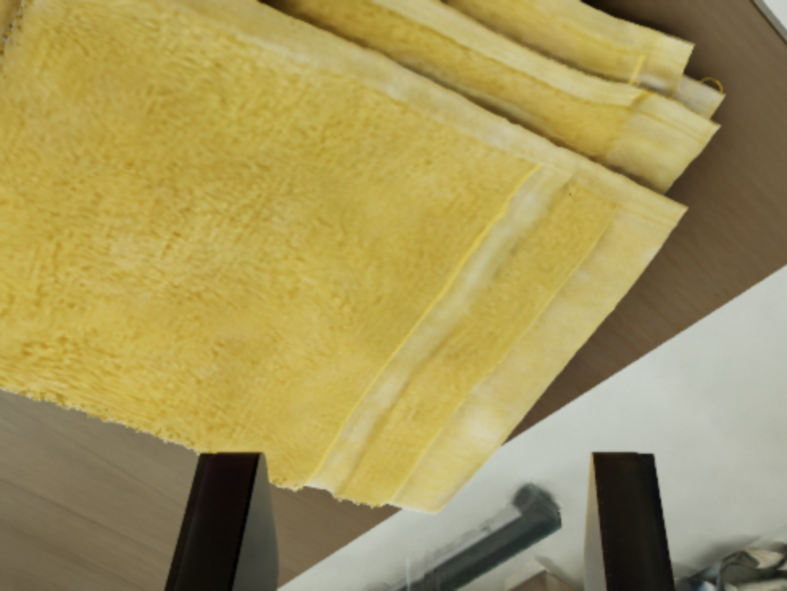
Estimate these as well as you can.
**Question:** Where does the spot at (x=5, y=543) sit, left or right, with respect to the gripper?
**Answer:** I'm going with left.

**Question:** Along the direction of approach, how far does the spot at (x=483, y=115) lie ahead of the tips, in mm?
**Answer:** It's 161 mm.

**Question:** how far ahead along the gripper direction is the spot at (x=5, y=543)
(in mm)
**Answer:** It's 198 mm.

